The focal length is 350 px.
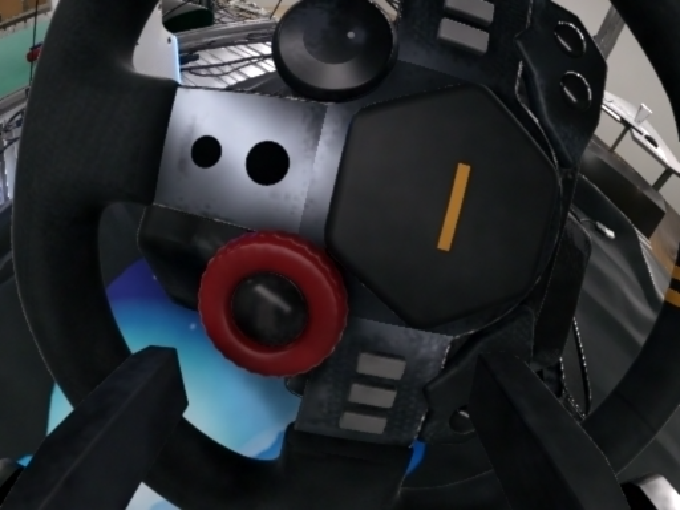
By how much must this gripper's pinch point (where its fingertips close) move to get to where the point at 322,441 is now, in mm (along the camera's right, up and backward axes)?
(-2, -30, -27)

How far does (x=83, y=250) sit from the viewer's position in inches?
3.31

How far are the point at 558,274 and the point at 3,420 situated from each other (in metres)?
0.356

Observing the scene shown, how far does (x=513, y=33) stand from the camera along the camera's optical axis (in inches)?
3.02

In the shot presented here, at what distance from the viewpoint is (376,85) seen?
0.081 meters

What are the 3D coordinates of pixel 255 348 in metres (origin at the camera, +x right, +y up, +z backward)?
(-0.022, -0.025, -0.087)

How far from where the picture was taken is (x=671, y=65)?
0.227 feet

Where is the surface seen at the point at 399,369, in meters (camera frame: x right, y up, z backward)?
(0.017, -0.033, -0.095)

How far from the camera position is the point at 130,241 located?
0.233m

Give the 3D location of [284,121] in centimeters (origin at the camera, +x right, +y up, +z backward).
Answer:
(-1.4, 3.5, -8.5)

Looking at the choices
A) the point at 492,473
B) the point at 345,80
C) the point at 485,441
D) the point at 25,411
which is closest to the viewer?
the point at 485,441

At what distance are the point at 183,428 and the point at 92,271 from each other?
0.201 ft

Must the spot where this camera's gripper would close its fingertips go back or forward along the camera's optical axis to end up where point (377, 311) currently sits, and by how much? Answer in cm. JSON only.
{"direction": "forward", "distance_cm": 2.5}

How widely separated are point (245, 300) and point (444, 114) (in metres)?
0.068

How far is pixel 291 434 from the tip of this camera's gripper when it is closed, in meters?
0.041

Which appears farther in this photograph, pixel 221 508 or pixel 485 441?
pixel 221 508

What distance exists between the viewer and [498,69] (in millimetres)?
80

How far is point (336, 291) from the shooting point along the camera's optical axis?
0.083 metres

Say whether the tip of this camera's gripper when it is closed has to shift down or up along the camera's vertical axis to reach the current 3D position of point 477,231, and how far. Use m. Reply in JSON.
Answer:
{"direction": "up", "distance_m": 0.035}

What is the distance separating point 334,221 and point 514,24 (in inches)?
3.11

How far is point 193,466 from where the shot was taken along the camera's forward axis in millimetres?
92

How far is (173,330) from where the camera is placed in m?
0.208

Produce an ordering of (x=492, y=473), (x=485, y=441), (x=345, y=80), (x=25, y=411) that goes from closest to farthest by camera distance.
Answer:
(x=485, y=441), (x=345, y=80), (x=492, y=473), (x=25, y=411)

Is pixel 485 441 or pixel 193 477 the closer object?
pixel 485 441

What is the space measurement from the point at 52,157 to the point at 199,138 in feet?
0.139

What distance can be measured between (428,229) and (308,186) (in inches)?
1.29

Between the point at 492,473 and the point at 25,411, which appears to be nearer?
the point at 492,473
